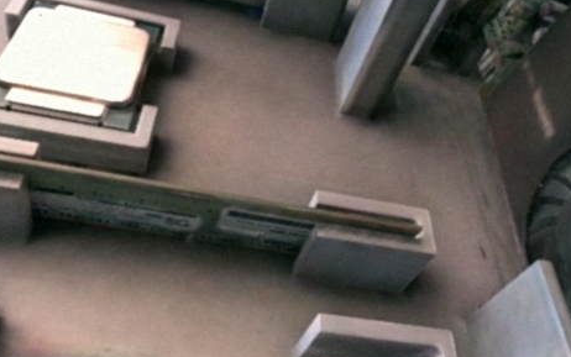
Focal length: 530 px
From the viewpoint of this photo, the silver cpu at (92, 83) is 168 mm away.
From the viewpoint of this photo, the green ram module at (209, 211) is 146 mm away.
Depth comparison of the point at (287, 311) and the point at (314, 95): the farther is the point at (314, 95).
Between the point at (347, 116) and the point at (11, 111), the greater distance from the camera belongs to the point at (347, 116).
From the lens, the point at (29, 156) is about 137 mm away.
Looking at the point at (477, 178) and the point at (197, 197), the one further back is the point at (477, 178).
